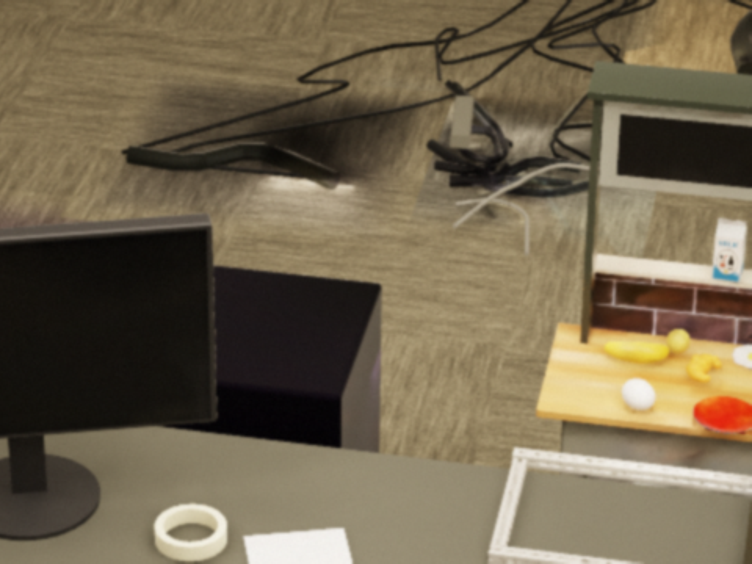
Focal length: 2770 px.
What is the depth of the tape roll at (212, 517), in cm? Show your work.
Physical size ≈ 9.9 cm
Edge pixels: (155, 532), (227, 532)
Size in the image = 227 - 155 = 72 px
Depth = focal length × physical size / size in the image = 2770 × 9.9 / 72 = 380.9 cm
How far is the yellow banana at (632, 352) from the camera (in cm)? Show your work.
Physical size ≈ 9.2 cm
Edge pixels: (606, 352), (668, 352)
Size in the image = 668 - 606 = 62 px
Depth = focal length × physical size / size in the image = 2770 × 9.2 / 62 = 411.0 cm
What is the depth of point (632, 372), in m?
4.13
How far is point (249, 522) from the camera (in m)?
3.87
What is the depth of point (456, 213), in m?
5.66
